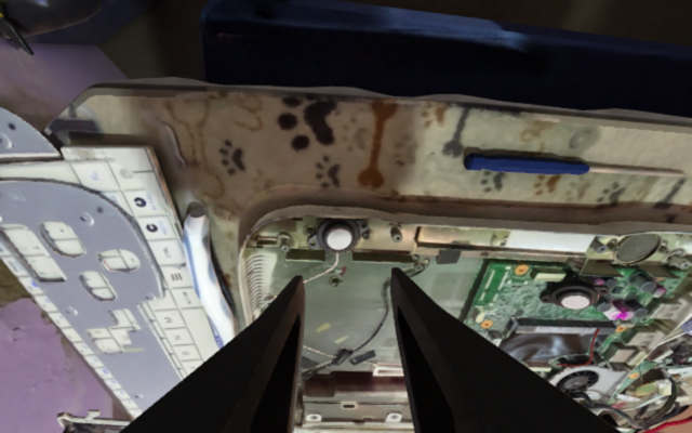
Side of the round black speaker @ (569, 299) with respect to the end effector: left or right?
Answer: Right, that's it.
Where does the grey plate @ (98, 225) sit laterally compared with the fingertips?
Answer: 121 millimeters left, approximately.
Is the screwdriver @ (510, 161) sitting left or right of the fingertips?
Answer: Right, I think.
Fingertips to the spot at (308, 14), what's the distance?
Answer: Around 157 millimeters, I'd say.
Along the direction of approach, how far does the screwdriver @ (510, 161) lie ahead of the tips?
Answer: Around 36 millimeters forward.
What left-right and up-down translation of the end effector aligns it with the spot at (200, 298), leaving depth alone?
Answer: The offset is 83 millimeters left and 38 millimeters down.
